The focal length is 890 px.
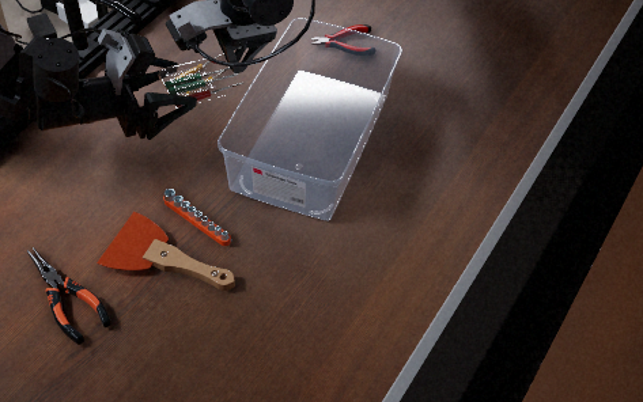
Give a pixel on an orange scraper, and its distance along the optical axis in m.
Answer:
(143, 249), 1.212 m

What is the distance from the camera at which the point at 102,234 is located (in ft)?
4.074

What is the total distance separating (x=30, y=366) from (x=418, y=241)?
54.2cm

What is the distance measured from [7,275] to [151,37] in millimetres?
510

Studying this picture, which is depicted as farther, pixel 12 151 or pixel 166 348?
pixel 12 151

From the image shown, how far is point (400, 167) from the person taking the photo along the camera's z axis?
1.349m

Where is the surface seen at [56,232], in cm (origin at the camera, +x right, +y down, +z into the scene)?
(-36.9, 4.4, 123.9)

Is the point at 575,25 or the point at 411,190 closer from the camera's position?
the point at 411,190

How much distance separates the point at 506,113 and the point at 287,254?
0.453 meters

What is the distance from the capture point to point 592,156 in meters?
0.848

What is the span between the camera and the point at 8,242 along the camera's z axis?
1.225 meters

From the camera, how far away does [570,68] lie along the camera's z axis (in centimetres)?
151.2

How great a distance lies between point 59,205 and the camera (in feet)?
4.165

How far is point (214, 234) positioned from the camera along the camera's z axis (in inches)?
48.71

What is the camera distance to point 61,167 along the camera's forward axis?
1315 millimetres

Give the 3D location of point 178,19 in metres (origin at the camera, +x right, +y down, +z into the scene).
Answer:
(-0.190, -0.242, 1.184)

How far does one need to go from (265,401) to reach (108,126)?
0.524 meters

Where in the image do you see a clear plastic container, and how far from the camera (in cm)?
[268, 156], 134.5 cm

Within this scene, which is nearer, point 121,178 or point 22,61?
point 22,61
